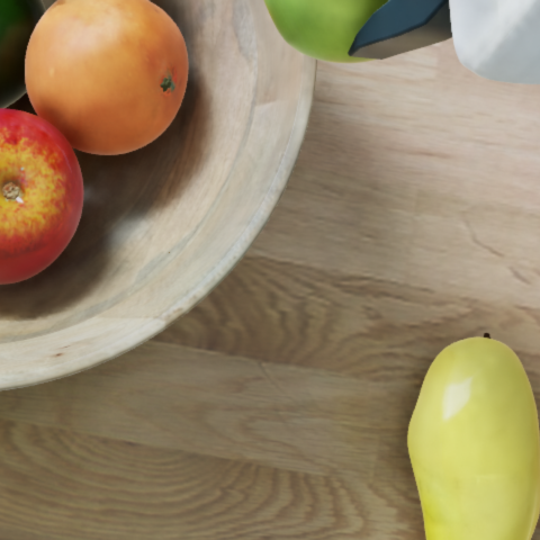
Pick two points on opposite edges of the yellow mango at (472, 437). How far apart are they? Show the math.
True size ≈ 6.3 cm
Edges: (407, 441), (539, 434)
Size in pixels = √((539 - 407)² + (441 - 434)²) = 132 px
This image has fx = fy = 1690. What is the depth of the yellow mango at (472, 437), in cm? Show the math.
Distance from the camera = focal length · true size / size in pixels = 1690 · 6.3 / 132 = 80.7 cm
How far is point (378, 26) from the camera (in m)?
0.65
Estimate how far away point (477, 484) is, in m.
0.78
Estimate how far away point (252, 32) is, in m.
0.79
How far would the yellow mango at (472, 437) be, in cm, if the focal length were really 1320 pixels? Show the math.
Distance from the camera = focal length · true size / size in pixels = 1320 · 6.3 / 132 = 63.0 cm
